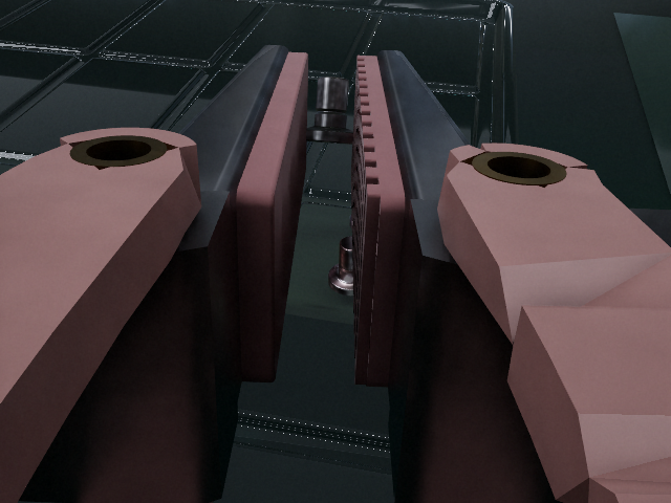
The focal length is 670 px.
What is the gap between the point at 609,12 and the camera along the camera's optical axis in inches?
11.35

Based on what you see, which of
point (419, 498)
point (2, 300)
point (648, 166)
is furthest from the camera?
point (648, 166)

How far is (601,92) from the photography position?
224 mm

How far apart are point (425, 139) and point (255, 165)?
0.017 metres

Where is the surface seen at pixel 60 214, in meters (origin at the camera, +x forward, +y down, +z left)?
(0.034, -0.002, 0.014)

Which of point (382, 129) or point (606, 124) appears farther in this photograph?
point (606, 124)

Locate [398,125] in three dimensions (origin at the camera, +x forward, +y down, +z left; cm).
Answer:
(6.9, -1.3, -0.7)

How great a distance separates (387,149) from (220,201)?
21mm

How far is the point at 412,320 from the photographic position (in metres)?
0.045

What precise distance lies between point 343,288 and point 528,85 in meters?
0.129

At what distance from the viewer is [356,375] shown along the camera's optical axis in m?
0.062

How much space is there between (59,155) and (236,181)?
0.051 feet

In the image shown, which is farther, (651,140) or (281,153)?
(651,140)

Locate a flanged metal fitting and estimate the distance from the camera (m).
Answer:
[331, 126], 0.107 m

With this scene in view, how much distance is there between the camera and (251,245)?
0.055 meters

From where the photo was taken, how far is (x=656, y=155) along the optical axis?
0.627ft

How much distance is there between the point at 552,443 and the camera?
0.025 m

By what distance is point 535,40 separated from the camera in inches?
10.26
